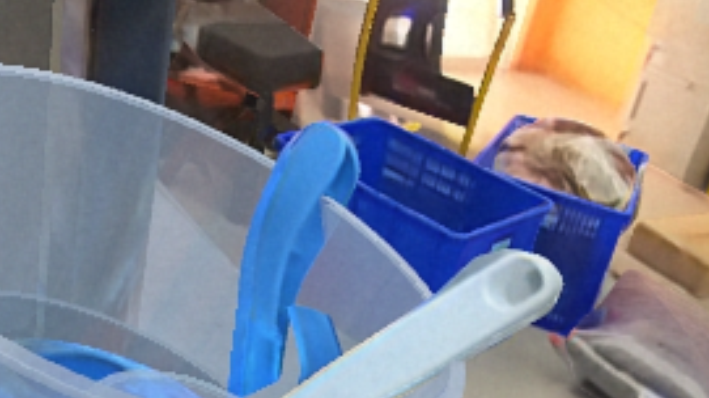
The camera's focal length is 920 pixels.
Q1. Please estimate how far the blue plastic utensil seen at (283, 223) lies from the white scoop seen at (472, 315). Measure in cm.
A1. 7.9 centimetres

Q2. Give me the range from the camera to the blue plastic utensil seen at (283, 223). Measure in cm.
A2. 30.4 centimetres

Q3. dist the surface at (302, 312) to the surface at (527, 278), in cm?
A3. 6.6 centimetres

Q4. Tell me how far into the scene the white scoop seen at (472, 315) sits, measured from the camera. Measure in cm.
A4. 25.3 centimetres

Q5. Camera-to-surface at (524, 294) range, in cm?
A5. 26.0 centimetres

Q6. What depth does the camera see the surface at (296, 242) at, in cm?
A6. 30.6 centimetres

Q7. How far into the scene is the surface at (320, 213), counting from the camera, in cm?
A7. 31.3 centimetres

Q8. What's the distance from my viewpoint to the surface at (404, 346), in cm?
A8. 24.6 centimetres

